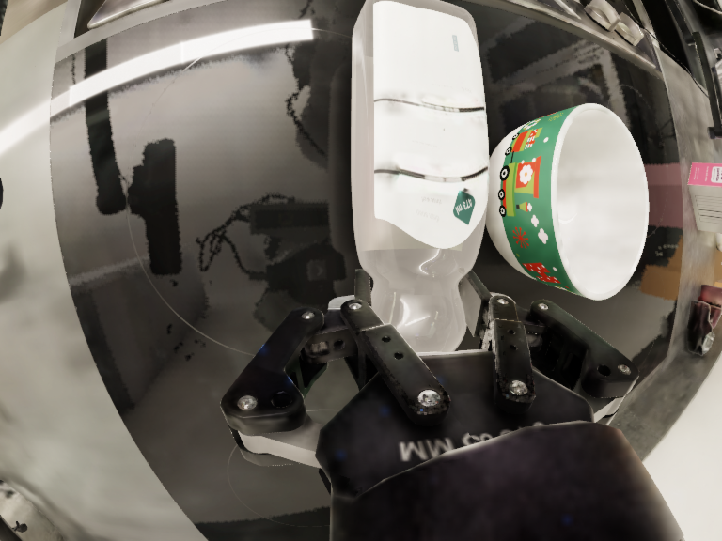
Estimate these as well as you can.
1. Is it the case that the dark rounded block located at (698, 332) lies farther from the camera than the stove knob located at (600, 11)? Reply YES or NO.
YES
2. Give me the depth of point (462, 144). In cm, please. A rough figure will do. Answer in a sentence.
The camera is separated from point (462, 144) by 13 centimeters.
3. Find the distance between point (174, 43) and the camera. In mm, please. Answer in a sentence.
Point (174, 43) has a depth from the camera of 146 millimeters.
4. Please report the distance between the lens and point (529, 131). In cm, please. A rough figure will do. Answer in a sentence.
The distance between the lens and point (529, 131) is 15 centimeters.
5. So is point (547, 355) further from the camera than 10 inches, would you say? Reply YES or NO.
NO
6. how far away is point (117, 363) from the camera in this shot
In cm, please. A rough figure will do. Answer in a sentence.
From the viewpoint of this photo, point (117, 363) is 17 centimeters away.
